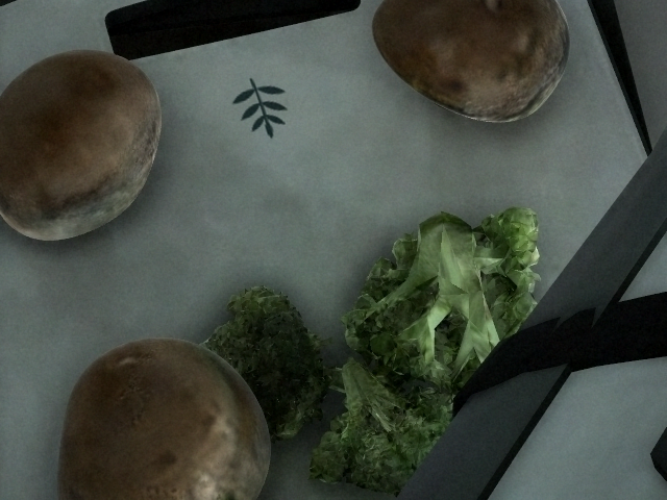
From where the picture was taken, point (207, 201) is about 0.730 m away.
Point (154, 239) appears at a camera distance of 0.724 m.
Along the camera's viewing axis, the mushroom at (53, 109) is 0.688 m out.
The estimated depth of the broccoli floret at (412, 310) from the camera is 0.699 m.
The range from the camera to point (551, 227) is 0.732 m.
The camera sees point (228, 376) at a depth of 0.659 m.
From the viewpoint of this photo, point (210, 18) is 0.771 m away.
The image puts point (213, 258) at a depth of 0.722 m.
